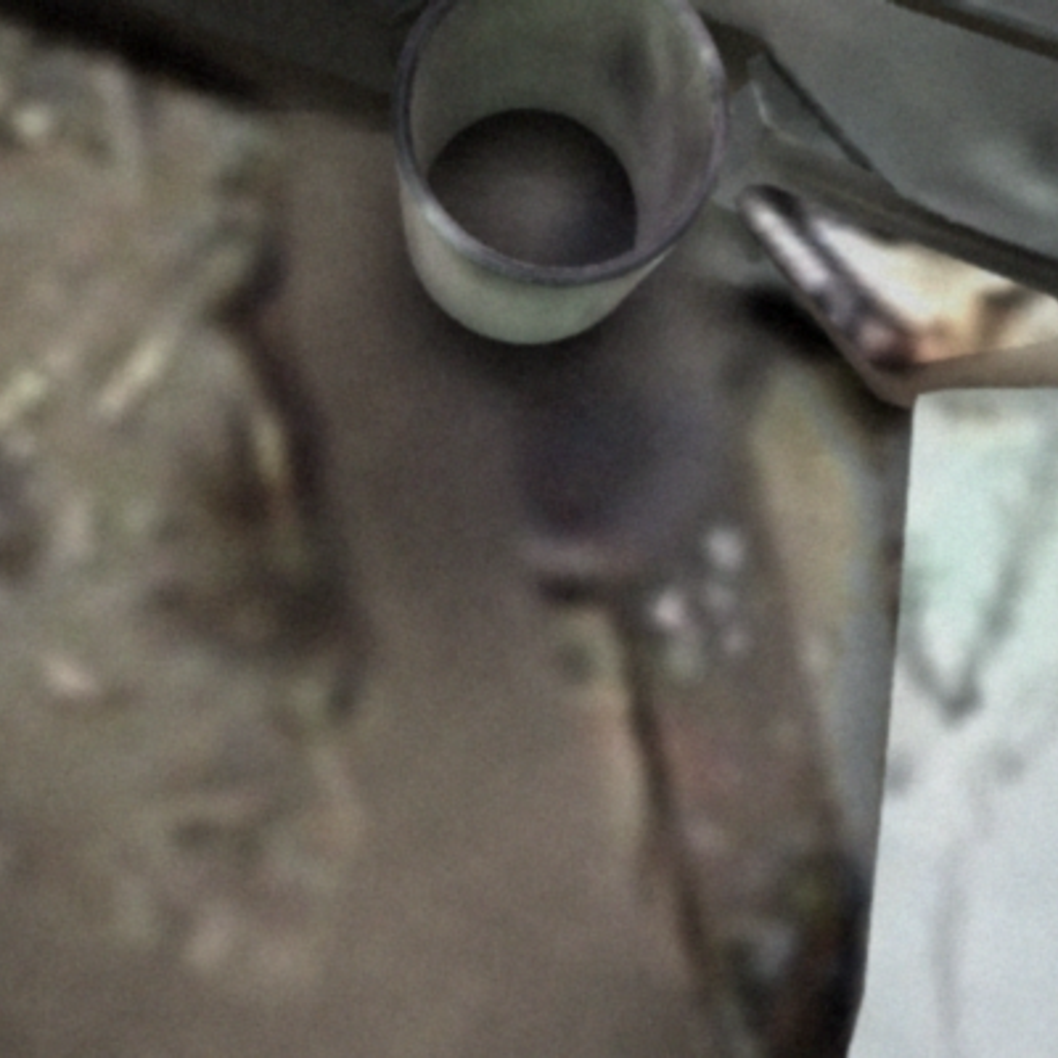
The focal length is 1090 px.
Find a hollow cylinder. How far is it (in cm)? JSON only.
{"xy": [657, 120], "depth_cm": 13.6}
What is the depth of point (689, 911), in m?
0.165
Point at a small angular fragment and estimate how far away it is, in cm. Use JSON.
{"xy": [927, 347], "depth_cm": 12.6}
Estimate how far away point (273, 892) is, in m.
0.162
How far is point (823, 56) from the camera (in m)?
0.124
